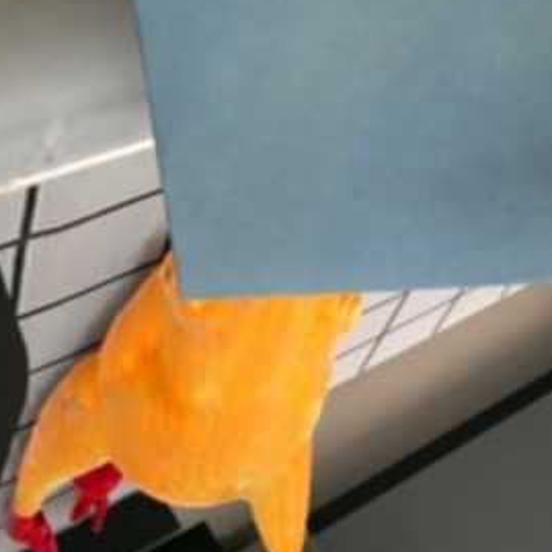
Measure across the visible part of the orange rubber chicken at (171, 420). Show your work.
True span ≈ 8.2 cm
Edge pixels: (54, 391), (311, 456)
Apparent span = √((311 − 54)² + (456 − 391)²) = 265 px
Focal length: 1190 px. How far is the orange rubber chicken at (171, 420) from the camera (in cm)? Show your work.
Distance = focal length × true span / apparent span = 1190 × 8.2 / 265 = 36.8 cm
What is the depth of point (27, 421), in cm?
39.1
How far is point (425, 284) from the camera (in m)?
0.151
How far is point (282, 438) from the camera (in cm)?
35.8
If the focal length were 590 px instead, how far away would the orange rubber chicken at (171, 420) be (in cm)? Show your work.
Distance = focal length × true span / apparent span = 590 × 8.2 / 265 = 18.3 cm
